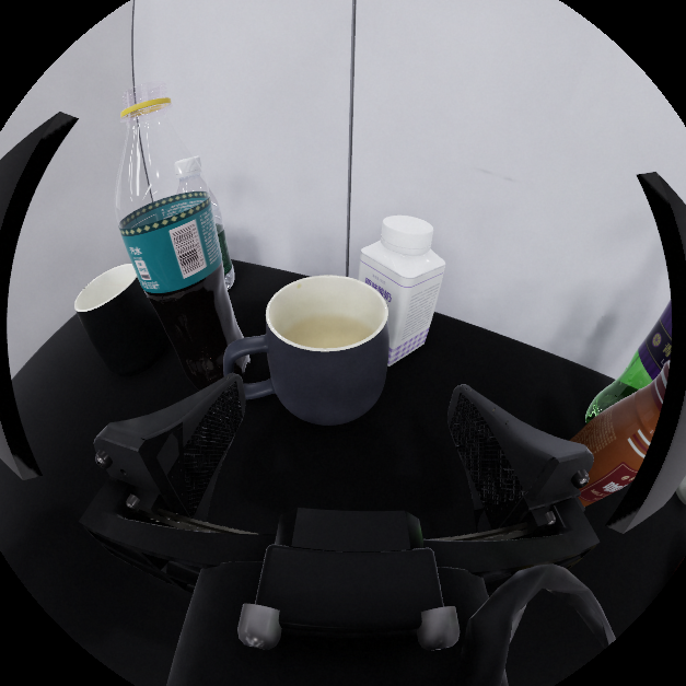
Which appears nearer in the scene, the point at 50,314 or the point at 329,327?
the point at 329,327

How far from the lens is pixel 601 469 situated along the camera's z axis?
10.8 centimetres

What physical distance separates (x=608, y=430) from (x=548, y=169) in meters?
0.22

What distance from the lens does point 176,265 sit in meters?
0.14

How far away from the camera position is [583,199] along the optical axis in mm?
163

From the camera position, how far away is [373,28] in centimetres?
13.3

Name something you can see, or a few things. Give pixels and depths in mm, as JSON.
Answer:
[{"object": "cola bottle", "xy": [148, 198], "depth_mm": 104}]

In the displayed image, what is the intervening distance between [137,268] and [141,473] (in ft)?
0.43

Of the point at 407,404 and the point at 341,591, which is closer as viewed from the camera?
the point at 341,591

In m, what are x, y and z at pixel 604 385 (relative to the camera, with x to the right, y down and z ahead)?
(0.326, 0.054, 0.234)

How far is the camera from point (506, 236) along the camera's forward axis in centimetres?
22.9

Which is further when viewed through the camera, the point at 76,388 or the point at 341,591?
the point at 76,388

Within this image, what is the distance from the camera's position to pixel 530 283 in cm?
24.5

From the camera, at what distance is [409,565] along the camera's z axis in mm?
25

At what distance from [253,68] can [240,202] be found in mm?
186

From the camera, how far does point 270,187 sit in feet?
0.98

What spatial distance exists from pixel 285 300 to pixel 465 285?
0.20 m

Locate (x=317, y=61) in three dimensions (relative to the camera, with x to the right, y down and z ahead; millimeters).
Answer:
(-25, -277, 173)
